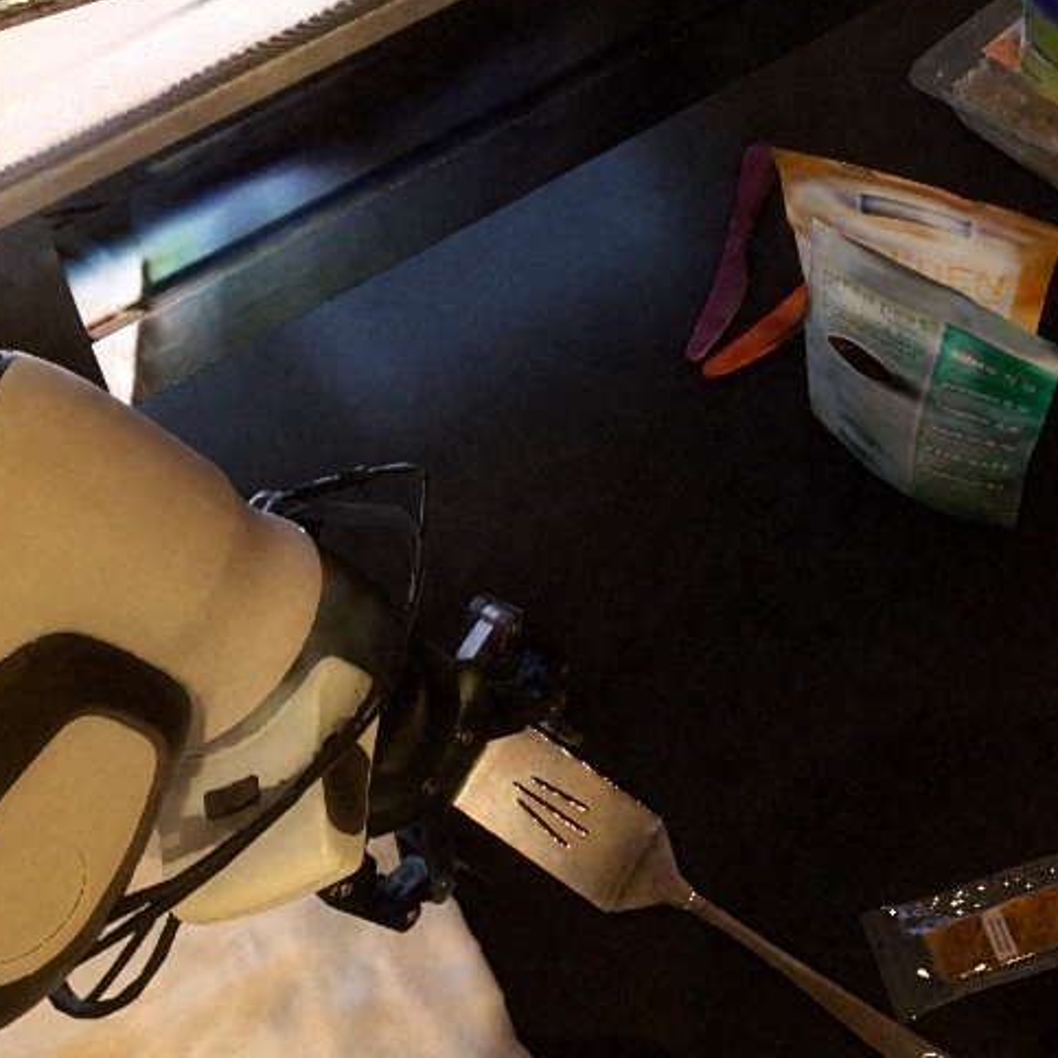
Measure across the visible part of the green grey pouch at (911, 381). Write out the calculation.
Real size ≈ 12.4 cm
Endpoints: (806, 329), (1035, 444)
Size in the image = √((1035 − 806)² + (444 − 329)²) = 256 px
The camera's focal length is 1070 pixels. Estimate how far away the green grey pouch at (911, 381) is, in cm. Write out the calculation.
Depth = focal length × real size / size in the image = 1070 × 12.4 / 256 = 51.8 cm
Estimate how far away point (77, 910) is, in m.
0.283
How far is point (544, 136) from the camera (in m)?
1.168
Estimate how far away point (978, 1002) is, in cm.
50.9
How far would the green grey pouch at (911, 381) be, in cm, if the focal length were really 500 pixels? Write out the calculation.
Depth = focal length × real size / size in the image = 500 × 12.4 / 256 = 24.2 cm
